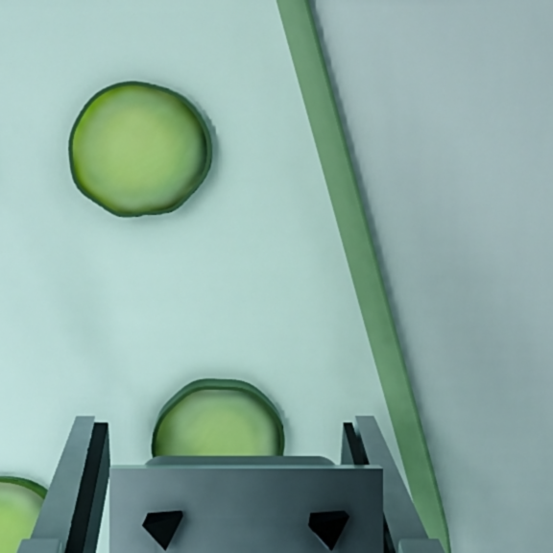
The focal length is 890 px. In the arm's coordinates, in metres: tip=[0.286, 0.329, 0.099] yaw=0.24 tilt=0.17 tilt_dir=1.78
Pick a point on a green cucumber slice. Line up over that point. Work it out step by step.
Green cucumber slice: at (132, 163)
Where the gripper would land: (223, 415)
Error right in the picture ~ -0.021 m
Error up in the picture ~ 0.059 m
Picture right, in the arm's axes = (cos(yaw), sin(yaw)) = (cos(0.24), sin(0.24)) = (0.971, 0.238)
Picture up, in the arm's axes = (-sin(yaw), cos(yaw)) = (-0.238, 0.971)
Move = error right * picture right + error up * picture up = -0.021 * (0.971, 0.238) + 0.059 * (-0.238, 0.971) = (-0.034, 0.052) m
Target = tip + move = (0.286, 0.329) + (-0.034, 0.052) = (0.252, 0.381) m
Distance to move = sqrt((-0.034)**2 + 0.052**2) = 0.062 m
Lined up to begin with (within 0.02 m)? 0.062 >= 0.02, so no
